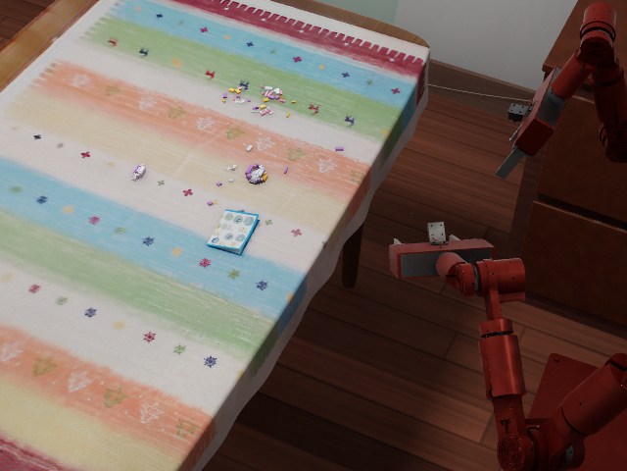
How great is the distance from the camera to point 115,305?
2.064m

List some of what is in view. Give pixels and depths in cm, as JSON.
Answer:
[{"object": "blue edged instruction sheet", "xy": [230, 241], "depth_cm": 216.9}]

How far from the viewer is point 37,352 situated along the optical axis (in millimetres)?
1987

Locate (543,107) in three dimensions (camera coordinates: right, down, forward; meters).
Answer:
(0.398, -0.221, 2.015)

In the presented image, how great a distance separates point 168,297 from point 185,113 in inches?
19.99

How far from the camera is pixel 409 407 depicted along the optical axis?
284.5 cm

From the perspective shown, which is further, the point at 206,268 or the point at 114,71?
the point at 114,71

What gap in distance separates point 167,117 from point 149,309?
0.522 m

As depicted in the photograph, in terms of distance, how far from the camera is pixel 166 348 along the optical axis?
200.1cm

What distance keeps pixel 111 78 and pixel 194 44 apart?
211 millimetres

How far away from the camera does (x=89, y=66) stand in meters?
2.532

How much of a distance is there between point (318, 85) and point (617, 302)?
39.02 inches

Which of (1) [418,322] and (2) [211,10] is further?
(1) [418,322]

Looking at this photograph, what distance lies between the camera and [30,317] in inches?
80.31

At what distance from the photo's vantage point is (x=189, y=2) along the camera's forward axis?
2.707 metres

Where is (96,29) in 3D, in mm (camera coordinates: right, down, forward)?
(-489, -463, 2623)

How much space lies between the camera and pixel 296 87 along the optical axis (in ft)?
8.208

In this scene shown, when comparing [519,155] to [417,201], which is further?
[417,201]
